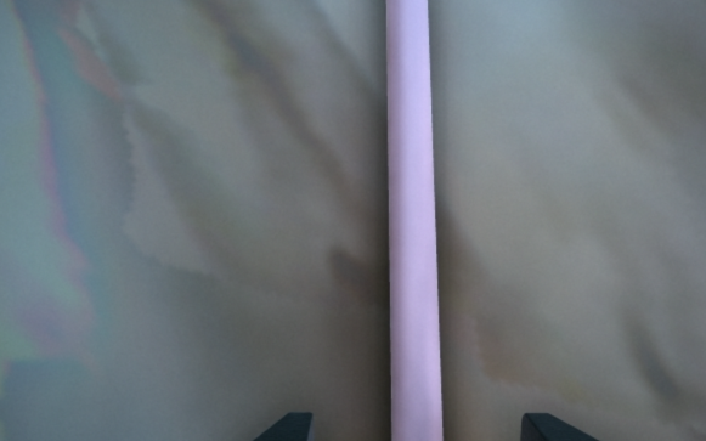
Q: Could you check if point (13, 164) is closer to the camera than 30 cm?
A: yep
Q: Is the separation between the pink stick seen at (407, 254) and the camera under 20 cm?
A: yep
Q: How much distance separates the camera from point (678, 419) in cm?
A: 11.9
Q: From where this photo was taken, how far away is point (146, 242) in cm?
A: 13.1
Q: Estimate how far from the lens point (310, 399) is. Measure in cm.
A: 12.0
